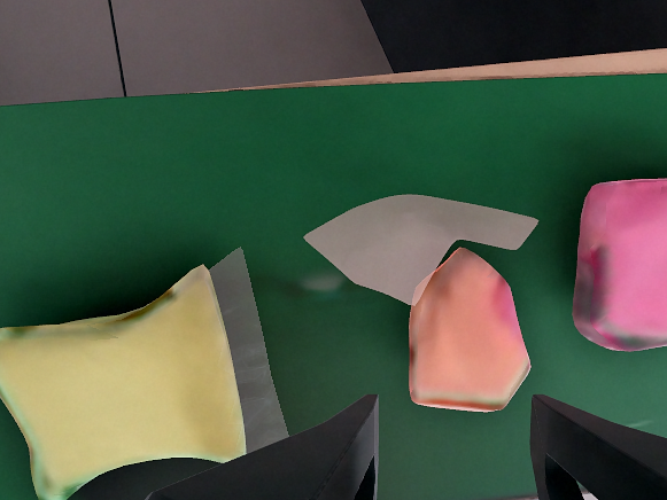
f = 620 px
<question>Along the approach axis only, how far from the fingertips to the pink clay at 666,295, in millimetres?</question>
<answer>25 mm</answer>
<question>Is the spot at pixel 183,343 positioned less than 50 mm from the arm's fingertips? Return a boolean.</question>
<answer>false</answer>
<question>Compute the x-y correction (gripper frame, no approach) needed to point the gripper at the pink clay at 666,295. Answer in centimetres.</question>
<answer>5.6 cm right / 2.1 cm up</answer>
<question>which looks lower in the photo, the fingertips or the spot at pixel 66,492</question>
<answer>the spot at pixel 66,492</answer>
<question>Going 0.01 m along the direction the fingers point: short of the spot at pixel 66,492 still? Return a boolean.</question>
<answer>true</answer>
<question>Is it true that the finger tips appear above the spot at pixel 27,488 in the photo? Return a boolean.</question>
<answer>true</answer>
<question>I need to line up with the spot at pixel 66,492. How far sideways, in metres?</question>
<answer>0.108 m left</answer>
